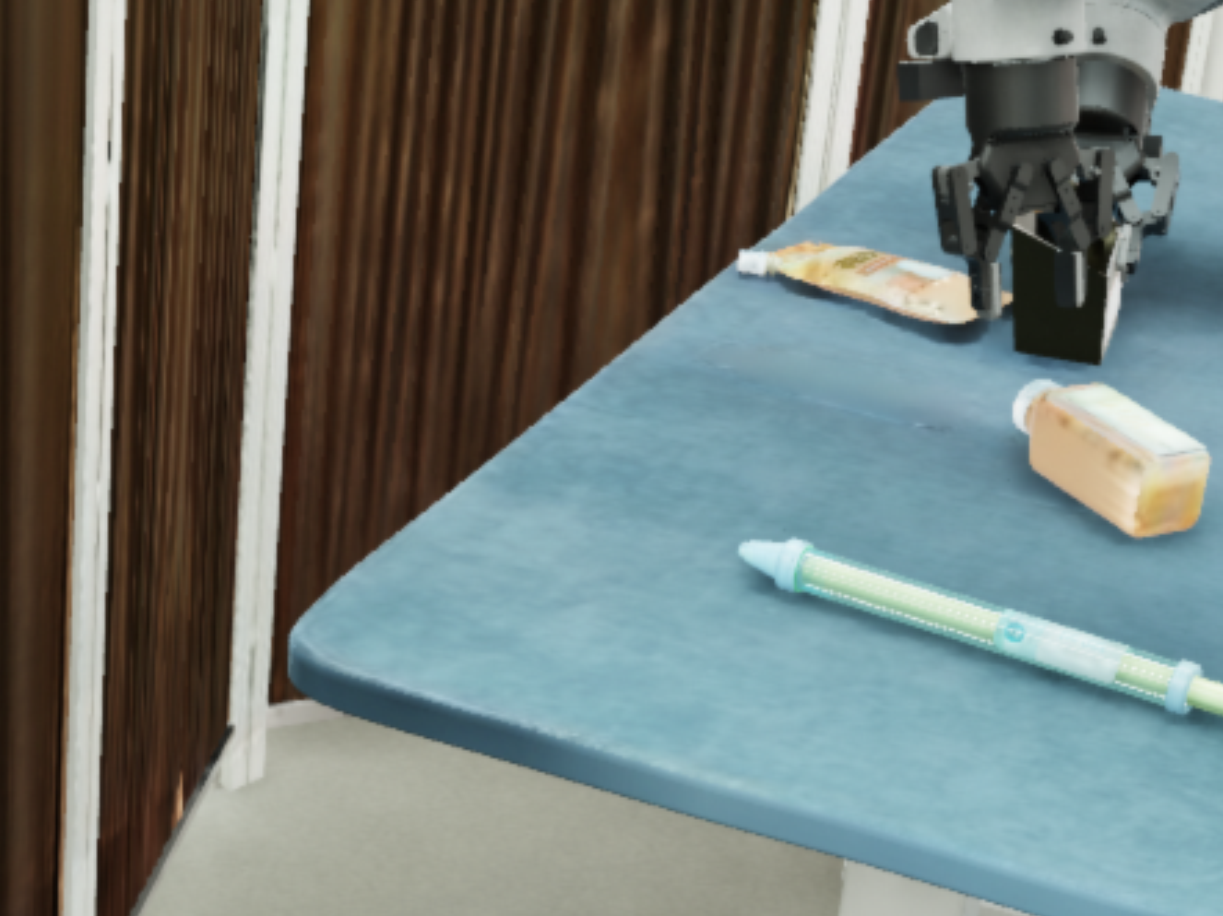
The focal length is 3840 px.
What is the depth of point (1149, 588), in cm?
248.8
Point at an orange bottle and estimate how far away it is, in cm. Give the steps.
Position in the image: (1166, 491)
Edges: (1029, 404), (1200, 511)
Apparent size = √((1200 - 1029)² + (511 - 404)²) = 202 px
True size ≈ 14.2 cm
Depth = focal length · true size / apparent size = 3840 · 14.2 / 202 = 269.9 cm
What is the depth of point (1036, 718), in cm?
231.7
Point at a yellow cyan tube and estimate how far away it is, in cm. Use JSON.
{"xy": [986, 629], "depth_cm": 236.8}
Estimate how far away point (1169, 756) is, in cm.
228.9
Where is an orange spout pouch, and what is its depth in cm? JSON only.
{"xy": [878, 278], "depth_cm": 285.7}
